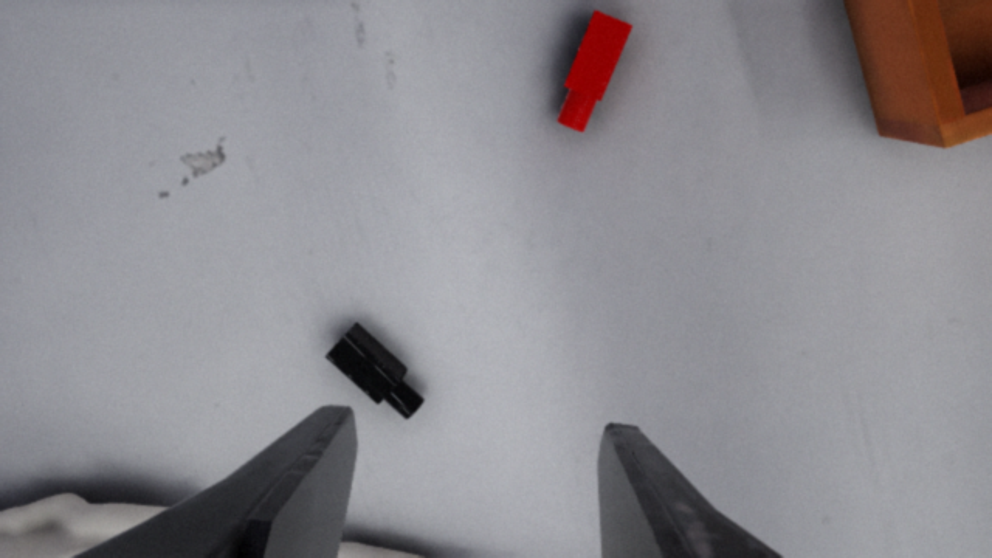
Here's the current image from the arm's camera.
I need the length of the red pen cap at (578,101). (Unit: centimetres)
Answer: I'd guess 3.3cm.
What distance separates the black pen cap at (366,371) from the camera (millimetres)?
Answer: Somewhere near 288mm.
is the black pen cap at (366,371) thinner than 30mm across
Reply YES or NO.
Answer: YES
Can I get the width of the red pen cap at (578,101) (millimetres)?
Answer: Best guess: 12mm.
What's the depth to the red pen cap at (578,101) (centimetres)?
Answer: 26.7cm or so.
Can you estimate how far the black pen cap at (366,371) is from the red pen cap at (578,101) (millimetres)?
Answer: It's about 107mm.
